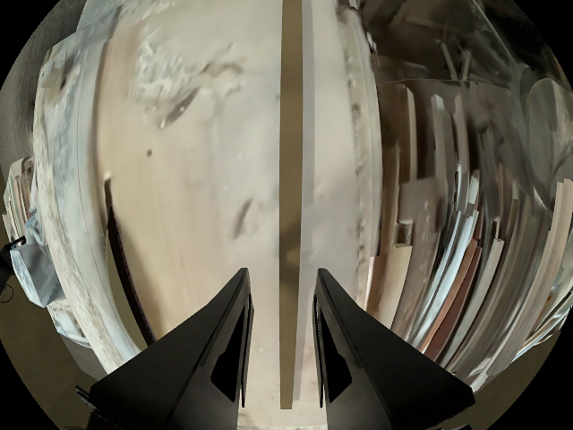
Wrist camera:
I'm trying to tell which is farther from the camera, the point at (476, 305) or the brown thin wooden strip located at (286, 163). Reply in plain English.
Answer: The point at (476, 305), I'd say.
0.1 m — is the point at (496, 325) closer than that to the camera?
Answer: No.
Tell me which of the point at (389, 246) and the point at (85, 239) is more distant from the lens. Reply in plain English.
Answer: The point at (389, 246), by depth.
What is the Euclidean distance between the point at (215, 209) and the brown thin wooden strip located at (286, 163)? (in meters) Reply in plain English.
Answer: Roughly 0.048 m in a straight line.
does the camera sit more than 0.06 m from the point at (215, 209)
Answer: Yes.
